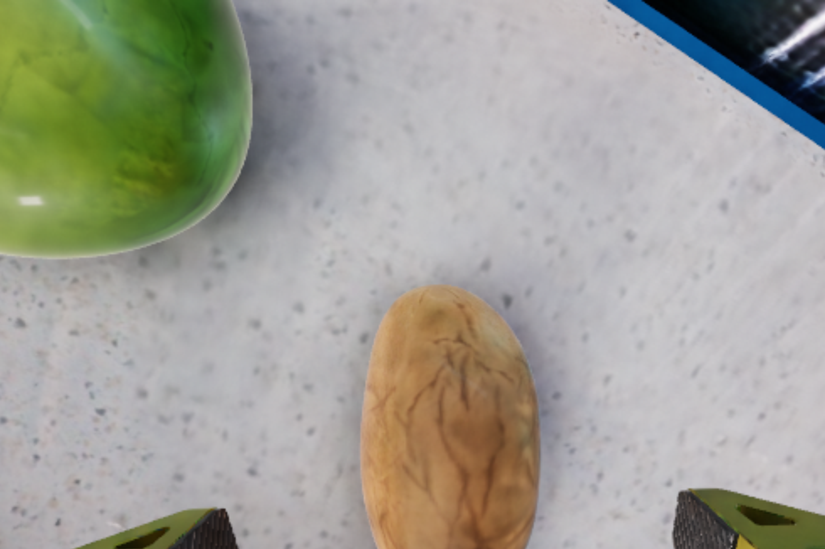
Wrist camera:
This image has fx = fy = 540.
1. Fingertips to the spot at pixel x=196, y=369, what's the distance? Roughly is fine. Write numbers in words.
Five inches.
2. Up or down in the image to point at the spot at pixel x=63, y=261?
Up.
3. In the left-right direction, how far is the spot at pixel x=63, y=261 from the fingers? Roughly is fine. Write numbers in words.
Left five inches.
